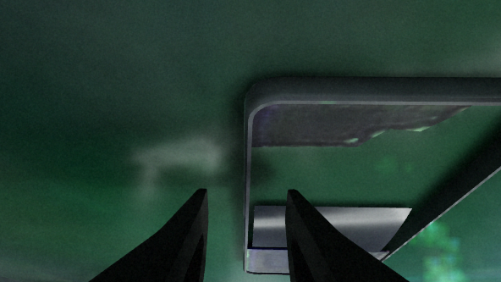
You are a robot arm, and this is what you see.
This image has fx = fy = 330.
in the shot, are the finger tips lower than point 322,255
no

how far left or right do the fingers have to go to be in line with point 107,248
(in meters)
0.082 meters to the left

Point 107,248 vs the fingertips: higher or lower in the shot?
lower

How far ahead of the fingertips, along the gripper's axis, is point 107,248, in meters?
~0.048 meters

